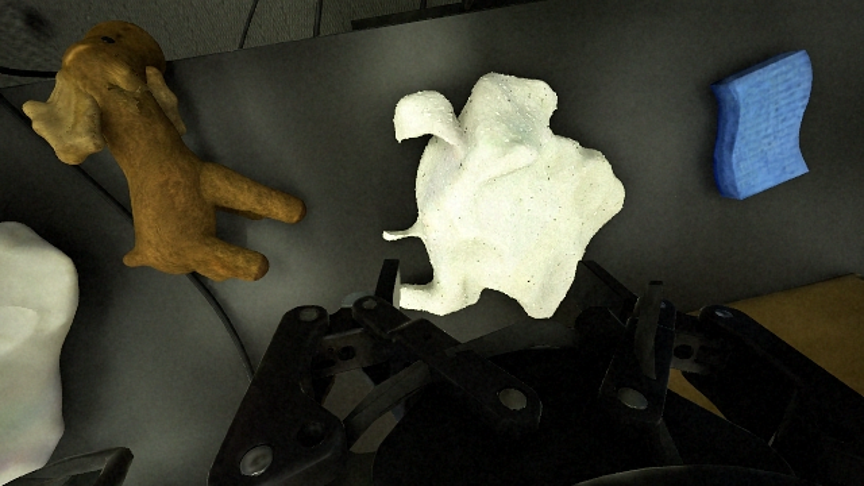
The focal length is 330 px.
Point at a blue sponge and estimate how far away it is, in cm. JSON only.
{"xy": [767, 119], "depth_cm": 29.2}
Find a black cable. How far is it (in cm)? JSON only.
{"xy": [6, 103], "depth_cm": 27.5}
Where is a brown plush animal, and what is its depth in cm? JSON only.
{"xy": [108, 62], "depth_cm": 22.3}
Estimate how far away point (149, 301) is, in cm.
36.3
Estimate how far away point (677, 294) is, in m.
0.38
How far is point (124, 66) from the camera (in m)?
0.23
